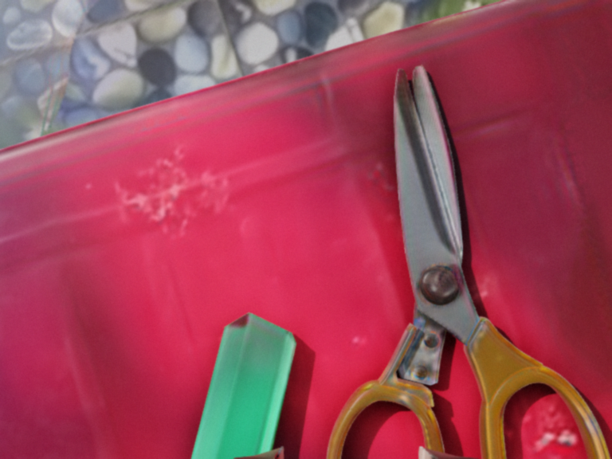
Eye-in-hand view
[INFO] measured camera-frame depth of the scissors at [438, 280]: 26 centimeters
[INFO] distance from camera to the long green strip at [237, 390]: 27 centimeters
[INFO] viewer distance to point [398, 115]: 27 centimeters
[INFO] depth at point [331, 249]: 27 centimeters
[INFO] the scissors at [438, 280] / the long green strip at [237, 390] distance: 8 centimeters
